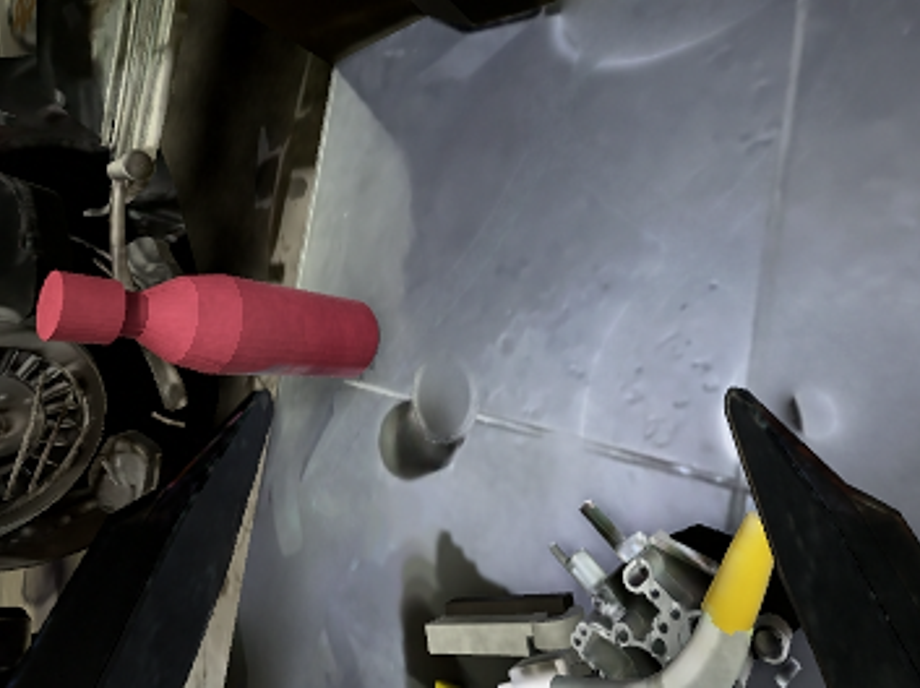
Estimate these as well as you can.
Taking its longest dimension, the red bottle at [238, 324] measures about 17.7 cm.
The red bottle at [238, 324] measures 6.4 cm across.
